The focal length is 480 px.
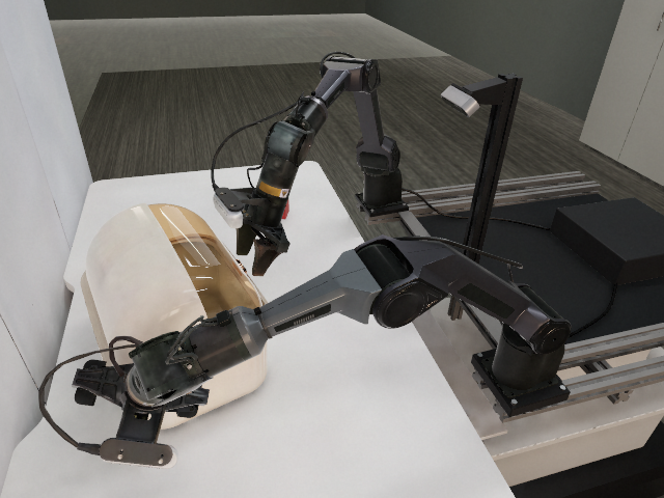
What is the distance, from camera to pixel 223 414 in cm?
79.2

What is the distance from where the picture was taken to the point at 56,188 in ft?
3.665

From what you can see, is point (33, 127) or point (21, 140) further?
point (33, 127)

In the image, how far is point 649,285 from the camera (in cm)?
103.7

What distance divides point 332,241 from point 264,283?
0.231 metres

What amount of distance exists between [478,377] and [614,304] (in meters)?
0.395

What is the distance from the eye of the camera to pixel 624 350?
872 mm

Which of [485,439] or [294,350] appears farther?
[485,439]

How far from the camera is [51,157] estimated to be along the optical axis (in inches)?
43.63

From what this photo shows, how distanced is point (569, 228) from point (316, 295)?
866 millimetres

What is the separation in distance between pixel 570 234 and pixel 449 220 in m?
0.287

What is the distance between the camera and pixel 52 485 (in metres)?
0.692

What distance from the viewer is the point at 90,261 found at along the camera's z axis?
2.624ft

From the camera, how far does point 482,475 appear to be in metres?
0.709

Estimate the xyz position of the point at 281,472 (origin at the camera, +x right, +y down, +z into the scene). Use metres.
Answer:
(-0.074, 0.330, 0.710)

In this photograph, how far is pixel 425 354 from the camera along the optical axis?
906 mm

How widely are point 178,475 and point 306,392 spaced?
0.766ft

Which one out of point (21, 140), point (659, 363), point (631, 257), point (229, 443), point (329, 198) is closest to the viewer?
point (229, 443)

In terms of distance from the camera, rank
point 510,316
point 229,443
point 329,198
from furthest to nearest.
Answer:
point 329,198, point 229,443, point 510,316

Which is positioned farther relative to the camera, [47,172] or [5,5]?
[47,172]

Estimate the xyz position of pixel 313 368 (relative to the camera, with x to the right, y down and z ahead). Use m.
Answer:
(-0.032, 0.217, 0.873)

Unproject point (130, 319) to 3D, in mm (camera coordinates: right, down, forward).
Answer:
(-274, 95, 659)

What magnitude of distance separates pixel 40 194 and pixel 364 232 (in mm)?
1808
